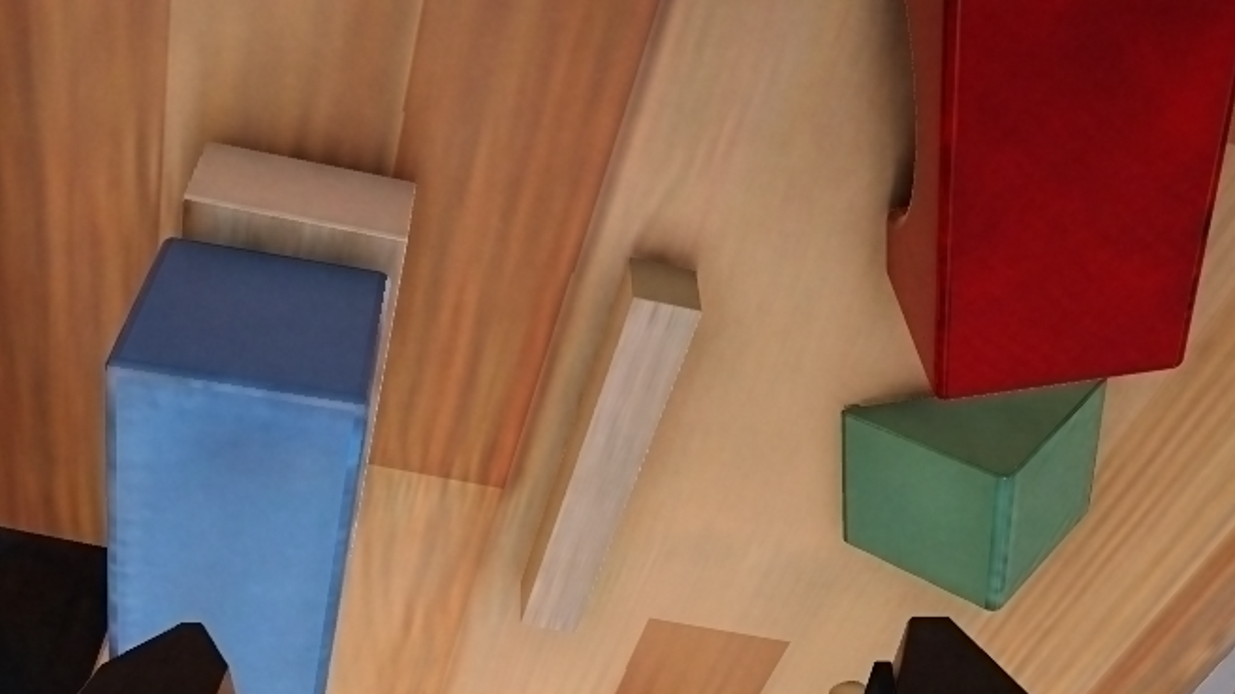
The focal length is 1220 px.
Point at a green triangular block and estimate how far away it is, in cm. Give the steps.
Pixel: (912, 471)
Edge pixels: (842, 516), (1091, 490)
Apparent span = √((1091 − 842)² + (516 − 490)²) = 250 px
Physical span ≈ 4.0 cm
Depth = focal length × physical span ÷ apparent span = 1220 × 4.0 ÷ 250 = 19.5 cm
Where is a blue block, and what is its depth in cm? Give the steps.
Pixel: (252, 339)
Edge pixels: (105, 456), (356, 495)
Apparent span = √((356 − 105)² + (495 − 456)²) = 254 px
Physical span ≈ 2.9 cm
Depth = focal length × physical span ÷ apparent span = 1220 × 2.9 ÷ 254 = 13.9 cm
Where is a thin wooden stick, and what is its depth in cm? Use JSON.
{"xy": [604, 463], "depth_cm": 18.7}
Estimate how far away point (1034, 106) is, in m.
0.127
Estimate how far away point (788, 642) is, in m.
0.230
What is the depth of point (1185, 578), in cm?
21.7
